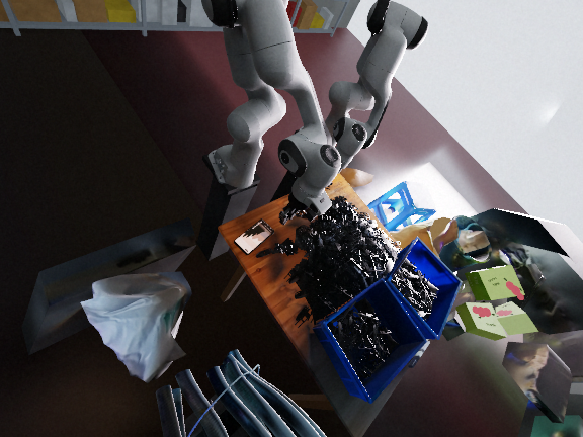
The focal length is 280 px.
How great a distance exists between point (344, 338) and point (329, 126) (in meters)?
0.959

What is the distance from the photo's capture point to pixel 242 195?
4.076ft

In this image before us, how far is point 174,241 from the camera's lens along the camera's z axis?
123.2 cm

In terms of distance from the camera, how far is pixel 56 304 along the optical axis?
0.988 metres

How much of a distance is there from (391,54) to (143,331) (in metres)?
1.236

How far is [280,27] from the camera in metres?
0.620

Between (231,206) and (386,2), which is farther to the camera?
(231,206)

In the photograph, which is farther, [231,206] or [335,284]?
[231,206]

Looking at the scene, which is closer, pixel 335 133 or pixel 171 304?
pixel 171 304

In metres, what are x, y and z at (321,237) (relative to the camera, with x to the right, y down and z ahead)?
(0.130, 0.081, 1.205)

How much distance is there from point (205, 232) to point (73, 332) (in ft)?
2.470

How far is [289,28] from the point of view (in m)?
0.639

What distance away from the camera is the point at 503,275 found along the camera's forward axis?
6.059ft

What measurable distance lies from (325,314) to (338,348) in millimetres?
177

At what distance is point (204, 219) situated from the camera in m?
1.513

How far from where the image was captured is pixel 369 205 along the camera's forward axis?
250.7 centimetres

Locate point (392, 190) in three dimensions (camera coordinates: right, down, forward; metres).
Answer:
(0.836, -0.231, 2.286)
